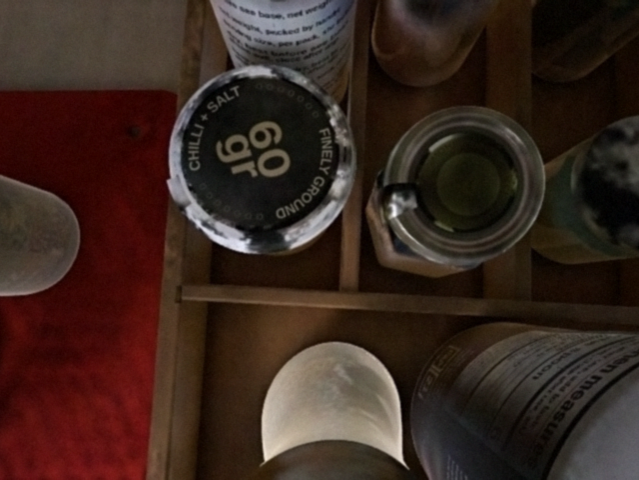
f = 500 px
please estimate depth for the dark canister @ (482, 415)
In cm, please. The depth is 12.6 cm.
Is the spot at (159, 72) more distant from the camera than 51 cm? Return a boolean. False
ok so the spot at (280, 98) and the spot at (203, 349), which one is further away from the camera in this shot That's the spot at (203, 349).
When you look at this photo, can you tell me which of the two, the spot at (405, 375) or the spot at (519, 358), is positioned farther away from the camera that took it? My answer is the spot at (405, 375).
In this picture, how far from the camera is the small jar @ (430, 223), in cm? Around 15.0 cm.
